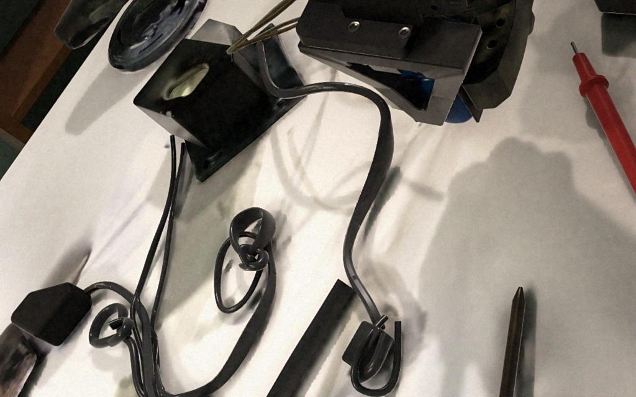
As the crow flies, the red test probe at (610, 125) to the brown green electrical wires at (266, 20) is 200 mm.
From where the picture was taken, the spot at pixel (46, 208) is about 645 mm away.
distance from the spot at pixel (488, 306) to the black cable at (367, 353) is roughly 59 mm
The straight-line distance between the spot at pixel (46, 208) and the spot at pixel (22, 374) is 170 mm.
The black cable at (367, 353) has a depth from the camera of 353 mm.
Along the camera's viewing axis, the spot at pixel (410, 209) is 402 mm out.
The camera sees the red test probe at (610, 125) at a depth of 343 mm.
